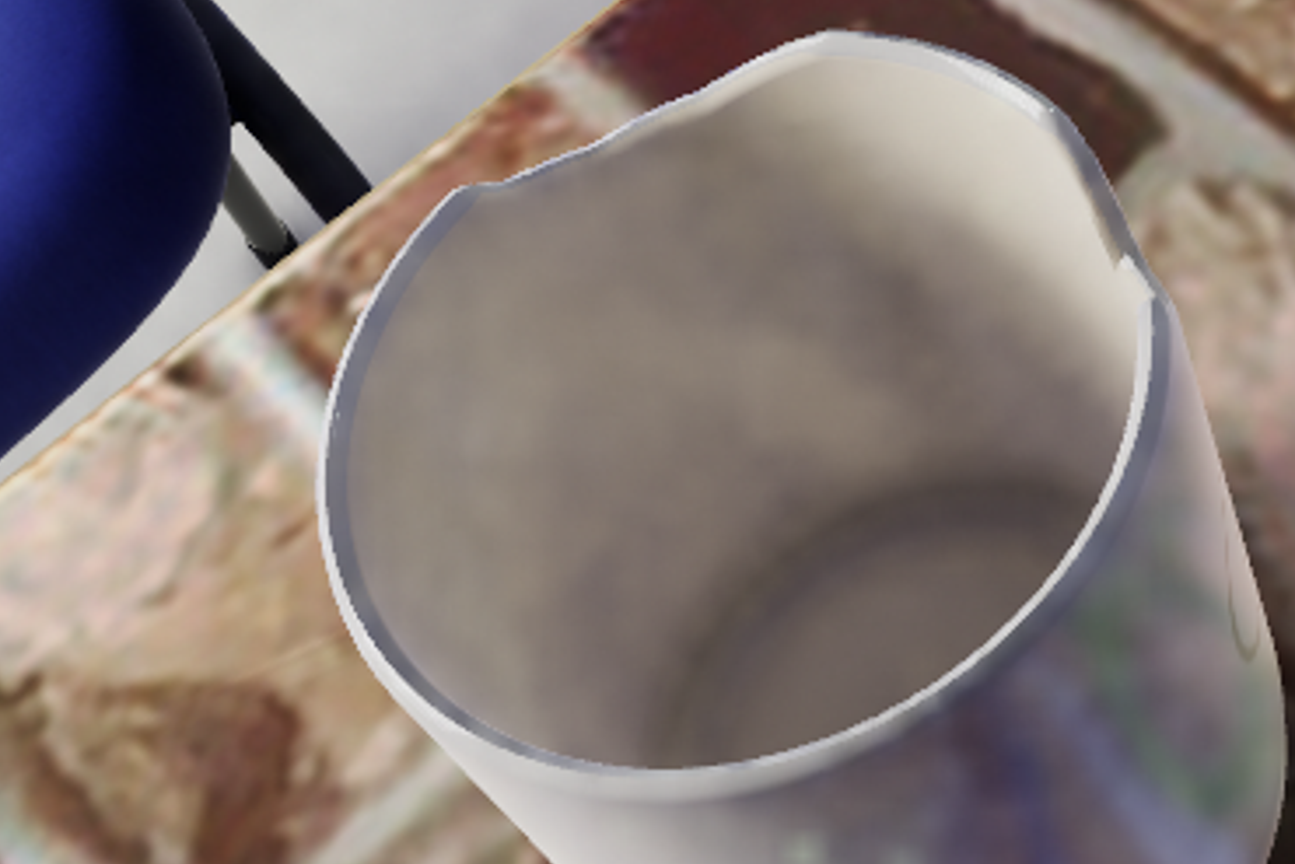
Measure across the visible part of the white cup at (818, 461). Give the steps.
True span ≈ 7.9 cm
Opposite edges: (319, 461), (1217, 461)
Apparent span = 1217 − 319 = 898 px
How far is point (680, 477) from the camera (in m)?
0.286
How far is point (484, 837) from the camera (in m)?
0.300
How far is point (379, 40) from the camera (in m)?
1.475
